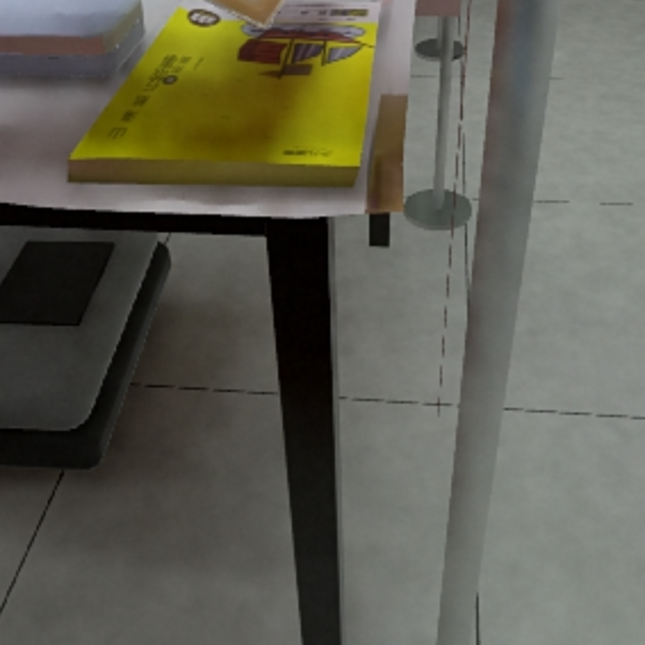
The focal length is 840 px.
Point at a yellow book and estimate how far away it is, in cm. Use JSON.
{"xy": [272, 101], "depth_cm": 52.1}
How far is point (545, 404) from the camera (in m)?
1.321
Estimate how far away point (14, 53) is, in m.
0.584
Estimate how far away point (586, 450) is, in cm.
124.6
